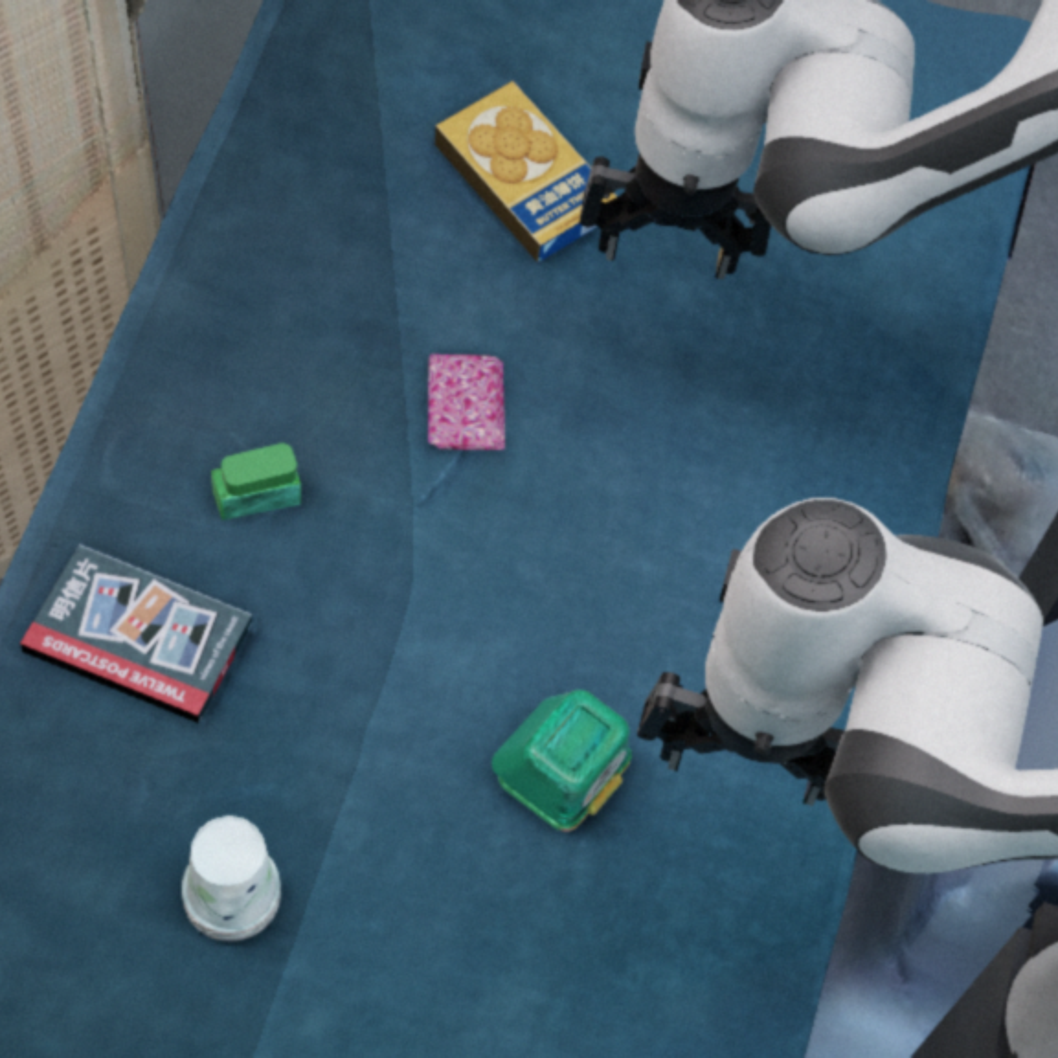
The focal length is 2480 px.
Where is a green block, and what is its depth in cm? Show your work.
Position in the image: (263, 476)
Endpoints: (213, 489), (297, 472)
Span in the image = √((297 − 213)² + (489 − 472)²) = 86 px
True span ≈ 6.8 cm
Depth = focal length × true span / span in the image = 2480 × 6.8 / 86 = 196.1 cm
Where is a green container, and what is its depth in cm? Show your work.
Position in the image: (562, 739)
Endpoints: (526, 806), (609, 707)
Span in the image = √((609 − 526)² + (806 − 707)²) = 129 px
True span ≈ 10.4 cm
Depth = focal length × true span / span in the image = 2480 × 10.4 / 129 = 199.9 cm
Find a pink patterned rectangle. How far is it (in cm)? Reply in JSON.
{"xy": [461, 390], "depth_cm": 207.8}
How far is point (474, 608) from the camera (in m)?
1.998
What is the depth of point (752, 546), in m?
1.353
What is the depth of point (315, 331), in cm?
208.9
